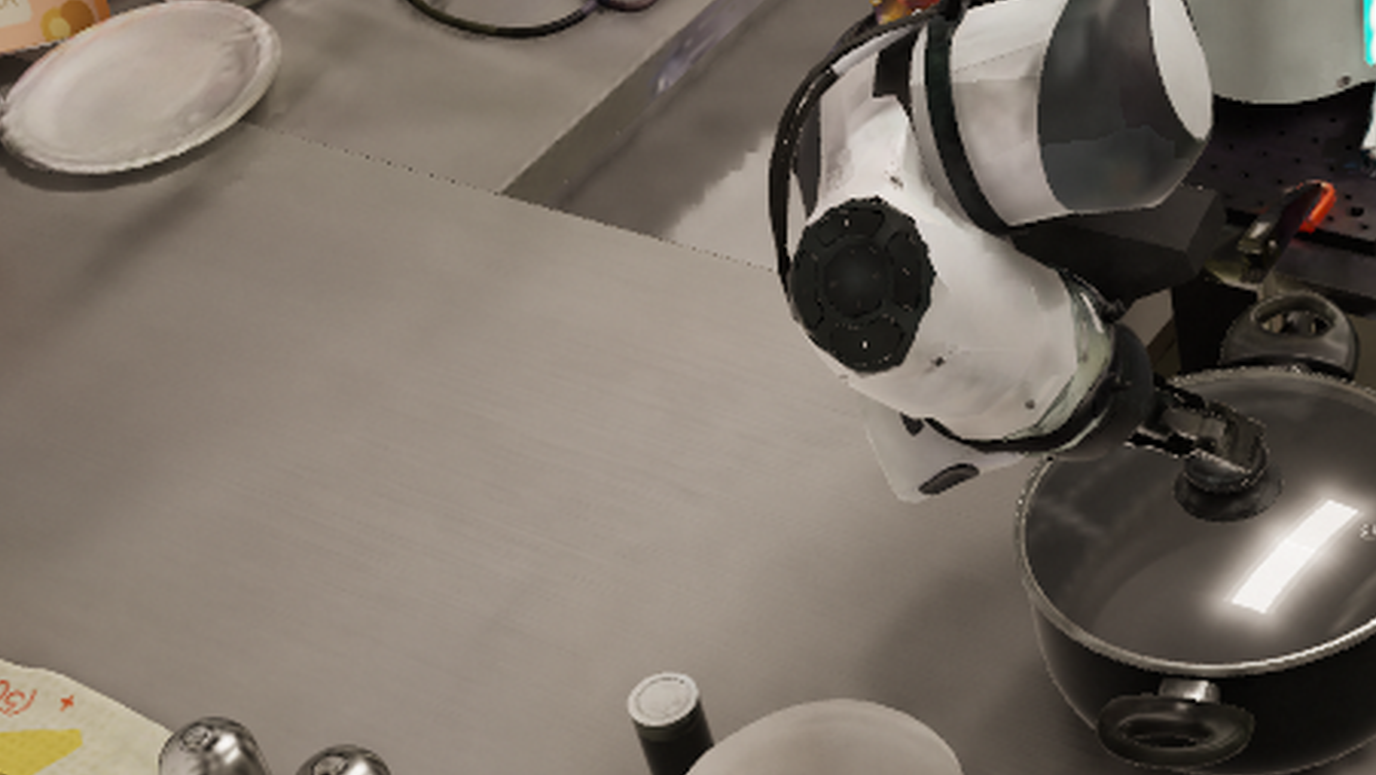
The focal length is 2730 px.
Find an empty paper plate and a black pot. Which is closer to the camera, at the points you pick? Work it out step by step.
Empty paper plate: at (135, 59), depth ≈ 230.2 cm
Black pot: at (1240, 742), depth ≈ 140.7 cm
Compare the depths: 140.7 < 230.2
Answer: black pot
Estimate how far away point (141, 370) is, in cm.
198.7
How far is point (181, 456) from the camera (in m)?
1.906
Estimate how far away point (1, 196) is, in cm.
218.8
